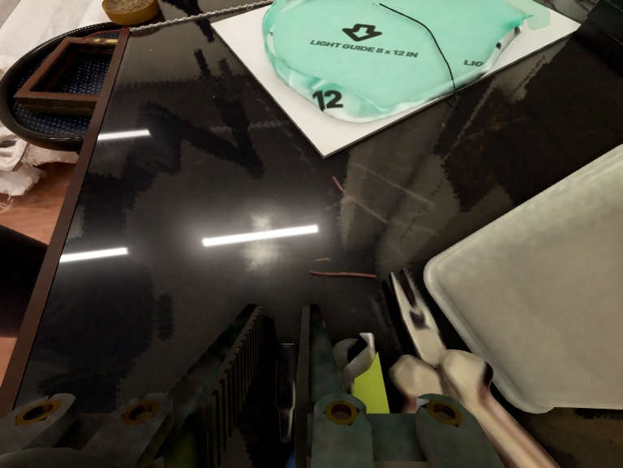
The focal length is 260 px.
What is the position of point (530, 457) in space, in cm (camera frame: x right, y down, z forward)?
(8.3, 8.5, 9.7)

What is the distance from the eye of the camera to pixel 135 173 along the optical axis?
178mm

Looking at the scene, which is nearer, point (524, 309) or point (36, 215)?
point (524, 309)

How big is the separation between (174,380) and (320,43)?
284 mm

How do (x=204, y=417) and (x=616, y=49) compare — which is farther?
(x=616, y=49)

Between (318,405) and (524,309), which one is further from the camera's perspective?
(524,309)

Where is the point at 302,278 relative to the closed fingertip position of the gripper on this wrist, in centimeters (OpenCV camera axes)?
(0.8, -1.9, 2.6)

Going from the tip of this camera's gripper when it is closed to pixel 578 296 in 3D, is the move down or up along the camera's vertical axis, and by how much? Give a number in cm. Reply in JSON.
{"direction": "up", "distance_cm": 2.5}

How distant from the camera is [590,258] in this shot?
2.73 inches

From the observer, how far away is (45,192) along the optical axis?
4.408ft

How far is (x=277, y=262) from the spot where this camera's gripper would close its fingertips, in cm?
4.1

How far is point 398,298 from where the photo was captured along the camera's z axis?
0.128 m

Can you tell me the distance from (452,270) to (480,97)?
6.72 inches

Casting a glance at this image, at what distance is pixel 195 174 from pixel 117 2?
24.9 cm

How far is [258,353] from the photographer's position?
0.110 meters

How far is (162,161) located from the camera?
0.182 metres

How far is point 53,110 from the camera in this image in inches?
17.55

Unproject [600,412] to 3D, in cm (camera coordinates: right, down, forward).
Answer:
(13.2, 8.2, 11.7)

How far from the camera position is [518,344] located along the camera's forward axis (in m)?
0.106

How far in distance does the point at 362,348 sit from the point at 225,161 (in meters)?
0.149

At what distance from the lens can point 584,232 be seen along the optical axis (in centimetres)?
6.8

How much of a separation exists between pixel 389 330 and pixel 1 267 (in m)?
0.578

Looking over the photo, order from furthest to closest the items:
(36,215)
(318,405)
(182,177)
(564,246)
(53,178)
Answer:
(53,178) → (36,215) → (182,177) → (564,246) → (318,405)

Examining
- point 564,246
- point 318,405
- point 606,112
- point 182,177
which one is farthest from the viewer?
point 606,112

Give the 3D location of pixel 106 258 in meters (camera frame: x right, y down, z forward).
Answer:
(-0.120, 0.015, 0.150)

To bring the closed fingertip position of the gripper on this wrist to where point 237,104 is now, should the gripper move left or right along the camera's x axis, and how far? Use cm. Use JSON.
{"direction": "left", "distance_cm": 4.7}

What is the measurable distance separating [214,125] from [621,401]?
0.816 ft
